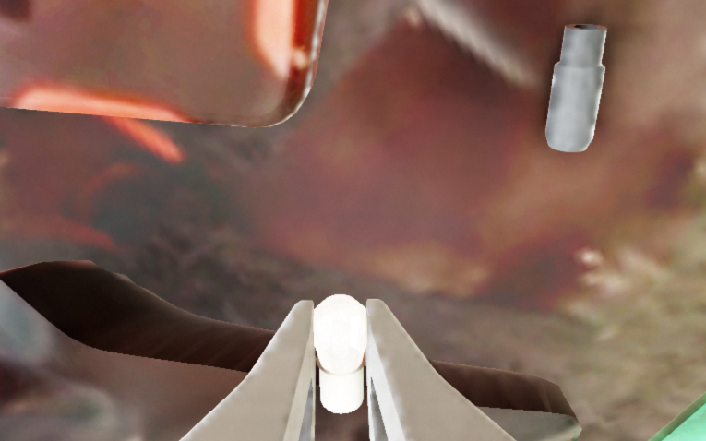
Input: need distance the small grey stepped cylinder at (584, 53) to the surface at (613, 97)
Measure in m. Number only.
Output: 0.022
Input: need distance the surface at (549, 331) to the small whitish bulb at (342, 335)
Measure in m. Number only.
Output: 0.111
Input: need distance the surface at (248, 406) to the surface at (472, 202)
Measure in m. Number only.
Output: 0.119
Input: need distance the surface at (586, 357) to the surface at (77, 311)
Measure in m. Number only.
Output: 0.160
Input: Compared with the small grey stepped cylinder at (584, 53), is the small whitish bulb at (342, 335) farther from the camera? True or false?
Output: false
